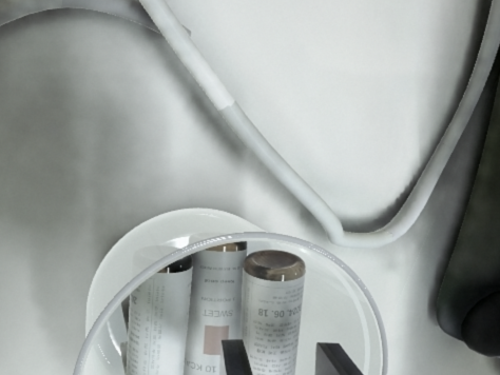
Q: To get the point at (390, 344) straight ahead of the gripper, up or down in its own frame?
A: down
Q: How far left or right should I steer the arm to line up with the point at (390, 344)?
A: 8.4 centimetres right
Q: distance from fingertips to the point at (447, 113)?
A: 16.1 centimetres
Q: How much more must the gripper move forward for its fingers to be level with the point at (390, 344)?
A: 10.4 centimetres
